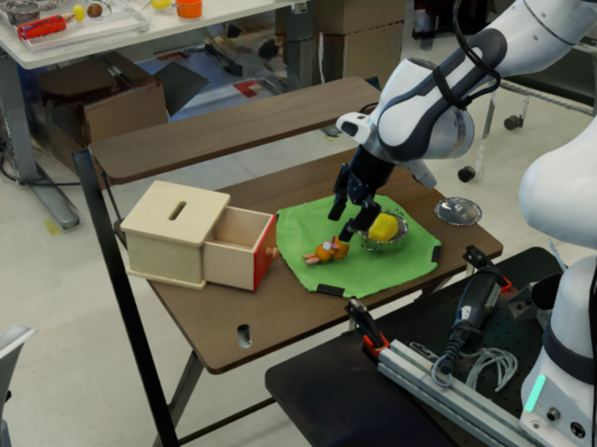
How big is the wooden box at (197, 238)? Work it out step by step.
True size: about 27.7 cm
Endpoints: (121, 223), (279, 255)
Size in pixels = sqrt((279 - 121)^2 + (255 - 223)^2) = 161 px
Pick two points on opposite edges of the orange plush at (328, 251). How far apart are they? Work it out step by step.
True size: about 8.1 cm
Endpoints: (305, 263), (345, 243)
Size in pixels = sqrt((345 - 305)^2 + (263 - 243)^2) = 45 px
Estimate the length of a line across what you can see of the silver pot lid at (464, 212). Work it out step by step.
True size: about 9.7 cm
Endpoints: (435, 206), (482, 216)
Size in pixels = sqrt((482 - 435)^2 + (216 - 206)^2) = 48 px
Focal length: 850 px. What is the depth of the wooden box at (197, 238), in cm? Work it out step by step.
Distance from the camera = focal length * true size / size in pixels = 850 * 27.7 / 161 = 146.2 cm
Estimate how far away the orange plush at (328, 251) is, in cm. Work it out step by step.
Distance from the camera = focal length * true size / size in pixels = 850 * 8.1 / 45 = 153.0 cm
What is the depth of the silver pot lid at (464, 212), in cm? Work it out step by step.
Distance from the camera = focal length * true size / size in pixels = 850 * 9.7 / 48 = 171.8 cm
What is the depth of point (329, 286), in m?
1.522
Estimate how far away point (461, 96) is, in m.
1.264
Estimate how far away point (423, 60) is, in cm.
142.5
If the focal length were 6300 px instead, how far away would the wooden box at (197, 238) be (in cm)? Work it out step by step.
Distance from the camera = focal length * true size / size in pixels = 6300 * 27.7 / 161 = 1083.9 cm
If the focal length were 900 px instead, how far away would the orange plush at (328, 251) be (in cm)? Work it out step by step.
Distance from the camera = focal length * true size / size in pixels = 900 * 8.1 / 45 = 162.0 cm
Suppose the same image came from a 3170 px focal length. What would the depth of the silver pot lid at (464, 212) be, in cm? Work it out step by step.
Distance from the camera = focal length * true size / size in pixels = 3170 * 9.7 / 48 = 640.6 cm
